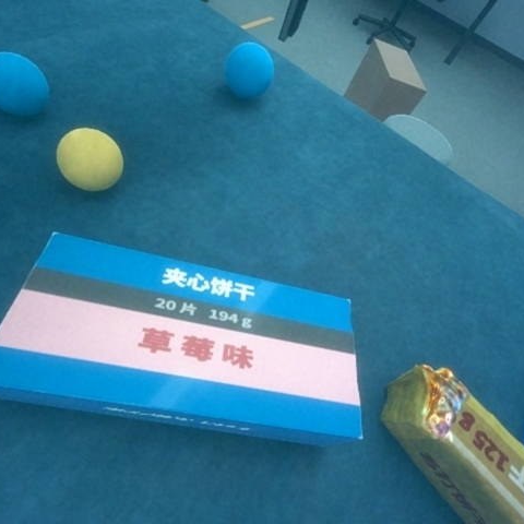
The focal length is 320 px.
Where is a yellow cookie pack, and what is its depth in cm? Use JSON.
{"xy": [445, 440], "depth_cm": 19.2}
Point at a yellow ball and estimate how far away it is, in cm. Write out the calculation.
Pixel: (95, 155)
Opposite edges: (90, 128), (90, 191)
Size in pixels = 191 - 128 = 63 px
True size ~ 4.8 cm
Depth = focal length * true size / size in pixels = 320 * 4.8 / 63 = 24.4 cm
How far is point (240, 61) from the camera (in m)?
0.38
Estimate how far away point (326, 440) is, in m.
0.19
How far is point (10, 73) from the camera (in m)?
0.27
